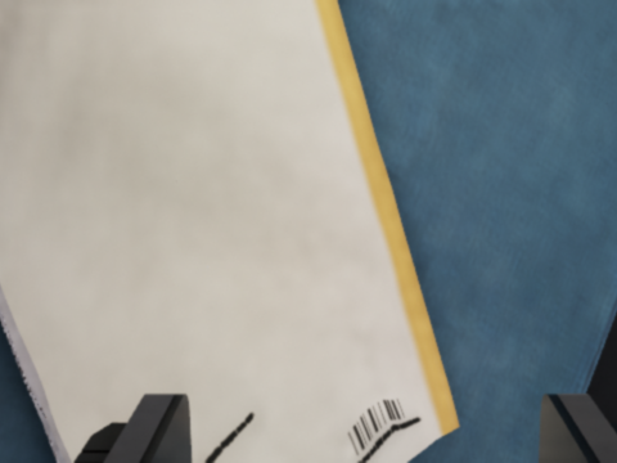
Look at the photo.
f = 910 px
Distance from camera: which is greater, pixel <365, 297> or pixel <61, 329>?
pixel <365, 297>
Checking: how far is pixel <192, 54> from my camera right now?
29.4 centimetres
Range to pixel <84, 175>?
27.2 centimetres
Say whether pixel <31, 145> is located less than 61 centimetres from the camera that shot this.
yep
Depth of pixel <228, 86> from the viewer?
30.2 centimetres
